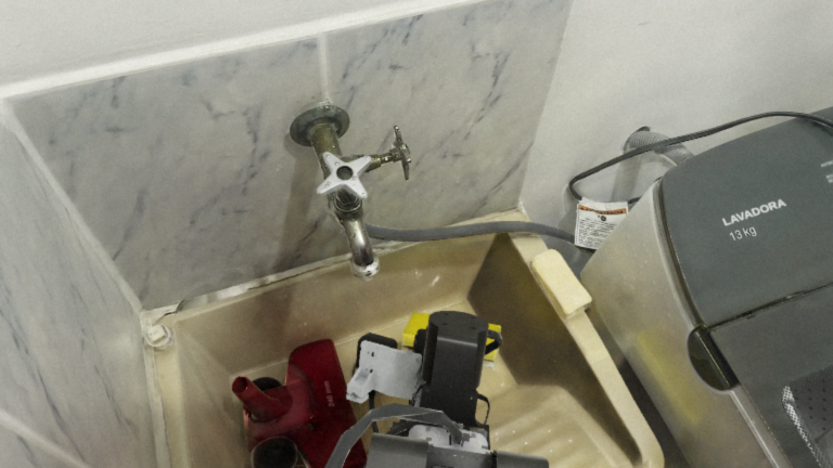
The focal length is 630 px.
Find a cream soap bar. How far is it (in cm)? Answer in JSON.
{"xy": [563, 299], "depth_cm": 78.1}
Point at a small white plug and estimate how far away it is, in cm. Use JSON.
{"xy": [156, 333], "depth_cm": 72.3}
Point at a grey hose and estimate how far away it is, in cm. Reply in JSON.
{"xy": [483, 226], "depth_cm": 80.4}
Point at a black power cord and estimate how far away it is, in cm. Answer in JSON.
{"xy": [796, 114], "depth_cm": 73.1}
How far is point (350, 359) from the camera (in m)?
0.96
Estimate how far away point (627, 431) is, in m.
0.72
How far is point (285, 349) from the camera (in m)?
0.93
